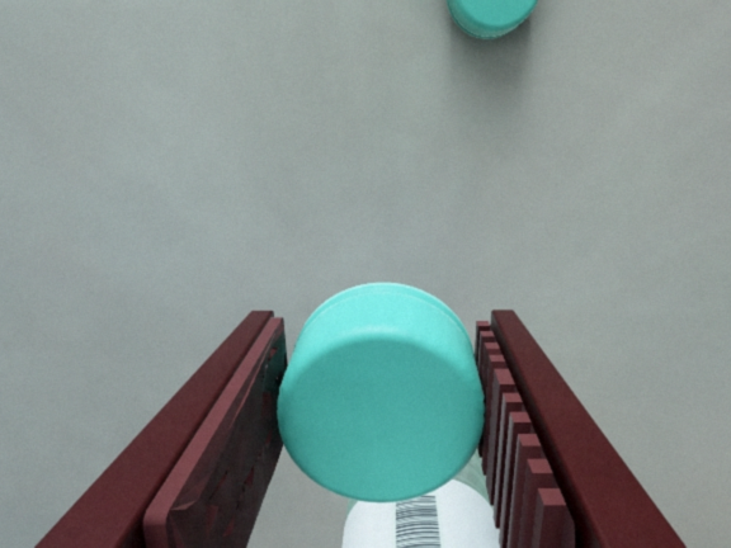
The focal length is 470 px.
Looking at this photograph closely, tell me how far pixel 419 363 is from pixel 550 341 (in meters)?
0.17

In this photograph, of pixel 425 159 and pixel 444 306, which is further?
pixel 425 159

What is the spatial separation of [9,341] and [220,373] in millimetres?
228

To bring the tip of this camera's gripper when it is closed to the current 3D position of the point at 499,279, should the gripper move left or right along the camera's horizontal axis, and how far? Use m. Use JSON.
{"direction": "right", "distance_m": 0.058}

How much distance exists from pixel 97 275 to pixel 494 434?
0.692 ft

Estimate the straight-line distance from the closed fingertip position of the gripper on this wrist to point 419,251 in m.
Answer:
0.13

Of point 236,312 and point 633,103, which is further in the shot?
point 236,312

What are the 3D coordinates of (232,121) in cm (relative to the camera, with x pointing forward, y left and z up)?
(19.5, 5.3, 6.2)

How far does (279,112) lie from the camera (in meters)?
0.19

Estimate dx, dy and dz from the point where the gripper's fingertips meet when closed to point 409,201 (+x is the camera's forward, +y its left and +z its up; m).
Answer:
(0.117, -0.016, 0.049)

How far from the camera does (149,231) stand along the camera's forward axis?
0.21 m

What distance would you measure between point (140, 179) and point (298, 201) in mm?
67

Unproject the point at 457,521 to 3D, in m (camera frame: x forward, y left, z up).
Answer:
(0.165, -0.033, -0.088)

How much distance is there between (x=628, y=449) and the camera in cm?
23.8

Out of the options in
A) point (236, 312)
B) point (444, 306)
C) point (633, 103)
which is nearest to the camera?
point (444, 306)

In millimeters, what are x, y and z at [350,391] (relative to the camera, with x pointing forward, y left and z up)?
(69, 2, -17)

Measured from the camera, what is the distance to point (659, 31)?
174 mm

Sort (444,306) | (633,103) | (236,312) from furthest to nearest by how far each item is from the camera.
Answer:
(236,312), (633,103), (444,306)

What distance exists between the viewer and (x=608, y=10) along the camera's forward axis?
0.568 ft

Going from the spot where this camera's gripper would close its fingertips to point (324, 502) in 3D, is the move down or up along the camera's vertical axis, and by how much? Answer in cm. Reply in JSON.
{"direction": "down", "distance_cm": 10.8}

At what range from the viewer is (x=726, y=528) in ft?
0.83

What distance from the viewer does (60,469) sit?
25.9 cm

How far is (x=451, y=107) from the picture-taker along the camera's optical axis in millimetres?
188

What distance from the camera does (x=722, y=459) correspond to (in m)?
0.24

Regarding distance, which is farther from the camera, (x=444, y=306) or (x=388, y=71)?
(x=388, y=71)

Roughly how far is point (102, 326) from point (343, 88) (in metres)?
0.16

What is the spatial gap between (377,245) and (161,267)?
98 mm
